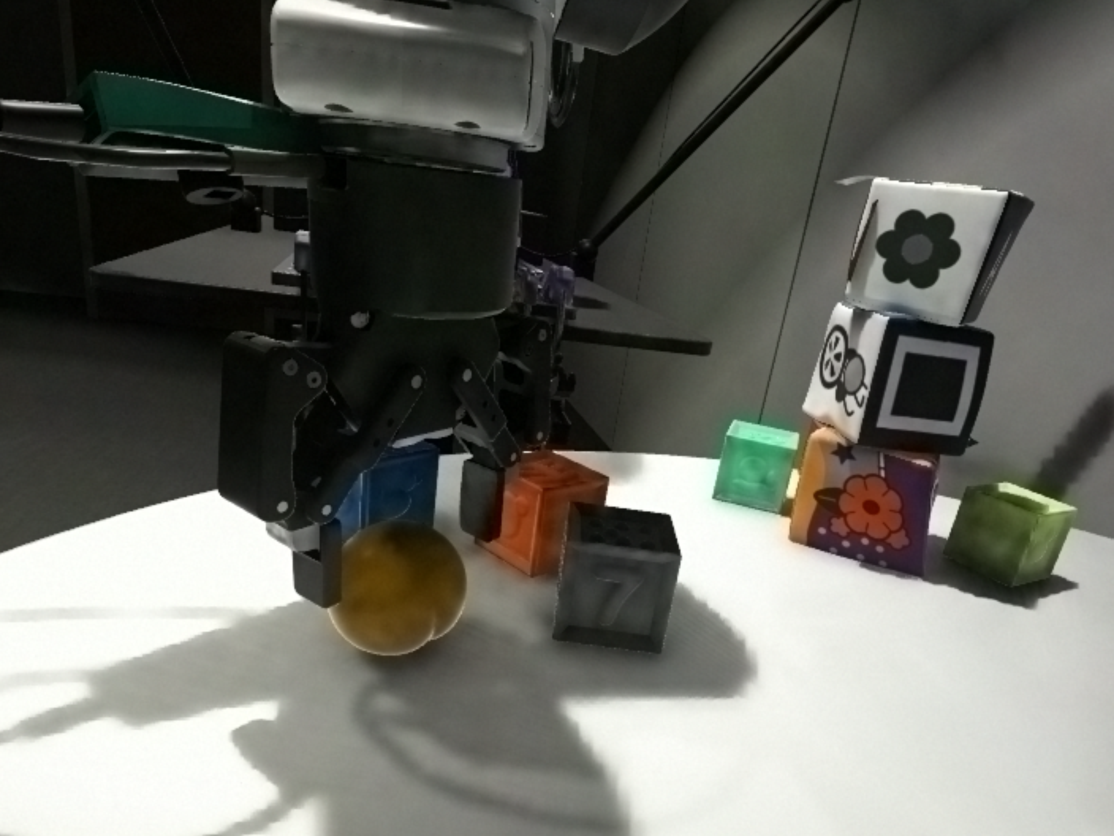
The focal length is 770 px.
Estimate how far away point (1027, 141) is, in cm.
126.7
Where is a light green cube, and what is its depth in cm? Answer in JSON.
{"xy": [1013, 550], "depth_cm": 51.9}
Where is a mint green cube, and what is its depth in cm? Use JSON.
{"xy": [747, 480], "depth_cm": 59.1}
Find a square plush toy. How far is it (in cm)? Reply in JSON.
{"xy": [901, 387], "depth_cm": 48.1}
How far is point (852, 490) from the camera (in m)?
0.51
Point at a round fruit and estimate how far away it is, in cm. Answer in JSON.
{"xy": [404, 611], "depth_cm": 31.4}
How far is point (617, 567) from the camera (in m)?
0.36
